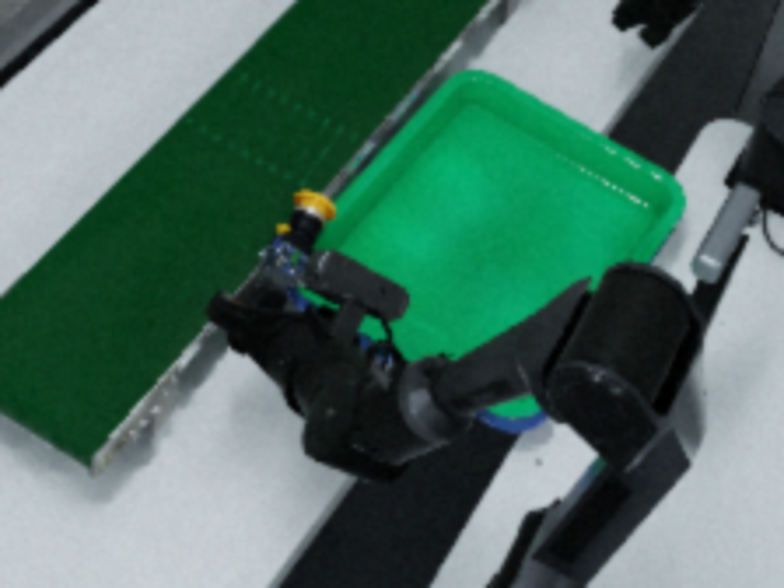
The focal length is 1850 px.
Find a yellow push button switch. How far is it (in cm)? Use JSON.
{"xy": [288, 264], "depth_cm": 149.7}
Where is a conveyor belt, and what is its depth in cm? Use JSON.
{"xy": [162, 397], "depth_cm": 144.1}
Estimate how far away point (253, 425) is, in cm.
149.4
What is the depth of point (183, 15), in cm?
177.2
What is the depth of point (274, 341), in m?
1.366
